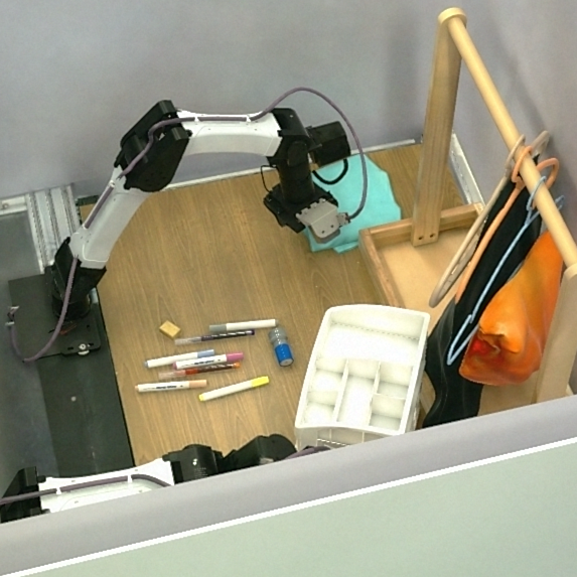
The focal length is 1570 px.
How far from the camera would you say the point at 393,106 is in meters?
3.028

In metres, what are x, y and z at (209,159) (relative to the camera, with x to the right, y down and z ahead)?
(-0.151, -0.248, 3.027)

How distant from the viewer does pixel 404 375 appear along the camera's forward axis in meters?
2.455

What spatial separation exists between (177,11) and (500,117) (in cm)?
67.1

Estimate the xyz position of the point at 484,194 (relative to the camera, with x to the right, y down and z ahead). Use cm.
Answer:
(37.1, -17.7, 297.0)

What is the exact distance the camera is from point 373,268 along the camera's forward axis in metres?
2.818

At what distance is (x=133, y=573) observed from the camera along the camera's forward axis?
1.550 metres

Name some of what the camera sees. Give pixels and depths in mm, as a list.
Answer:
- blue wire hanger (542, 179): 2248 mm
- orange hanger (484, 241): 2295 mm
- beige hanger (437, 293): 2292 mm

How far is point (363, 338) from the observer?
8.299 feet

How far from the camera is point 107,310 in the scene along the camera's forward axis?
2.815 metres

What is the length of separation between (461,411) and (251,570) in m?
0.926

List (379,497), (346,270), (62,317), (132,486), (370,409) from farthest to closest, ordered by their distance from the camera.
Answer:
(346,270) > (62,317) > (370,409) > (132,486) > (379,497)

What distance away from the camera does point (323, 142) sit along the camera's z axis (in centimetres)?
268.3

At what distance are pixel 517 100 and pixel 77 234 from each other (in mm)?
780

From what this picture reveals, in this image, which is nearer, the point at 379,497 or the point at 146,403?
the point at 379,497

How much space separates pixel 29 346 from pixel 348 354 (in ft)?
1.977

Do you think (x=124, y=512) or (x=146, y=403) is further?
(x=146, y=403)

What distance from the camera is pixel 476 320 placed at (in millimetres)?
2388
